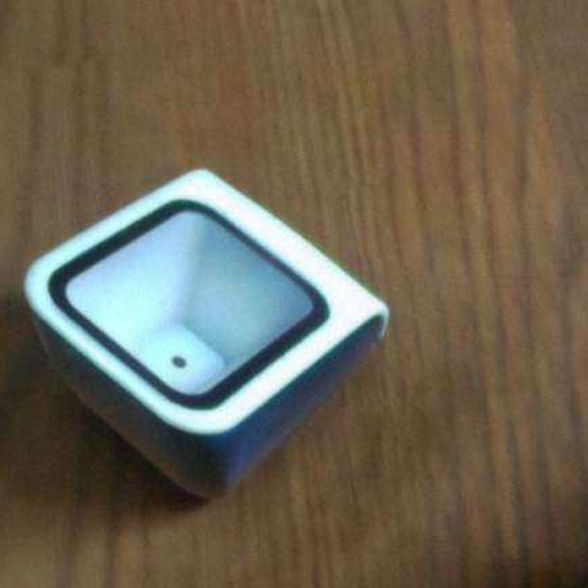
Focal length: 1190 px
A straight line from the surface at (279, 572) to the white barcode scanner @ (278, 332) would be 88 millimetres long.
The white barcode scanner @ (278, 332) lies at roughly 422 millimetres from the camera.
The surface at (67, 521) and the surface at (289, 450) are 88 millimetres apart.
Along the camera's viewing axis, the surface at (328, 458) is 457 millimetres out.
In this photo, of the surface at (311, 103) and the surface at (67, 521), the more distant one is the surface at (311, 103).
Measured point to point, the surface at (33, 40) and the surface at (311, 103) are 132 millimetres apart.
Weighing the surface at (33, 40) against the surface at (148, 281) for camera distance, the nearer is the surface at (148, 281).
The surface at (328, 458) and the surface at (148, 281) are 100 millimetres apart.
